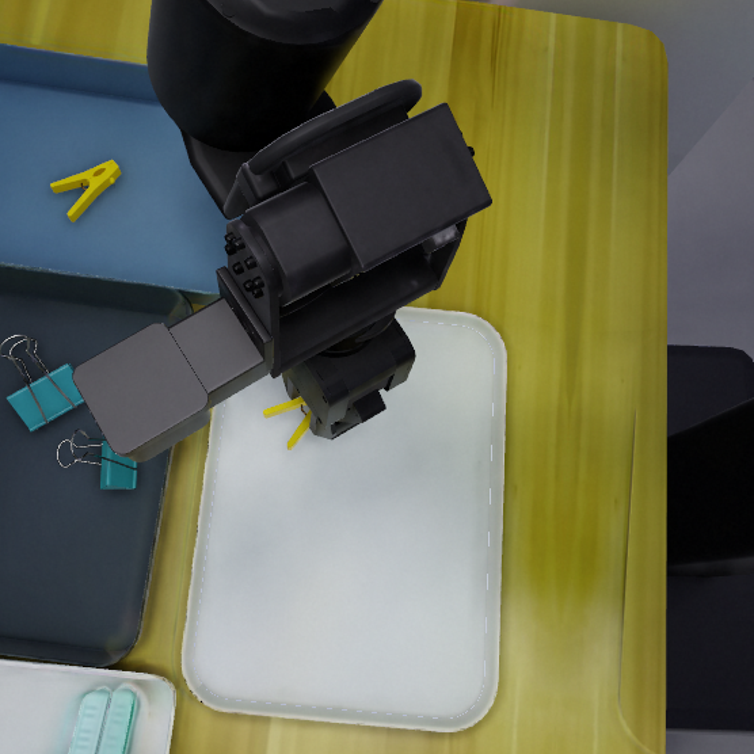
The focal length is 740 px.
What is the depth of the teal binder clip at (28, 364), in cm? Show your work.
Actual size ≈ 6.9 cm
Edge pixels: (12, 335), (58, 416)
Size in pixels = √((58 − 12)² + (416 − 335)²) = 93 px
Depth = focal length × actual size ÷ size in pixels = 740 × 6.9 ÷ 93 = 54.9 cm
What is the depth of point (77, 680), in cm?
51.7
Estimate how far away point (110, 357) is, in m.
0.321
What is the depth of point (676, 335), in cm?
139.8
